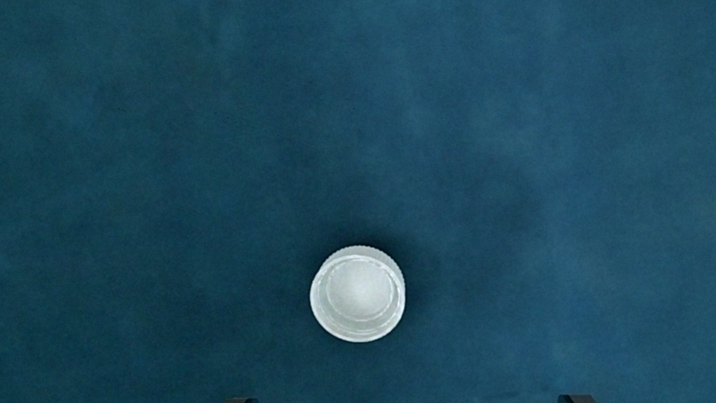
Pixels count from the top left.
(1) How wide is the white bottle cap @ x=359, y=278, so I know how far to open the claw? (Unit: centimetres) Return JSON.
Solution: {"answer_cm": 2.9}
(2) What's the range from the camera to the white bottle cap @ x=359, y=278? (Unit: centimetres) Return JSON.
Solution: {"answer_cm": 19.9}
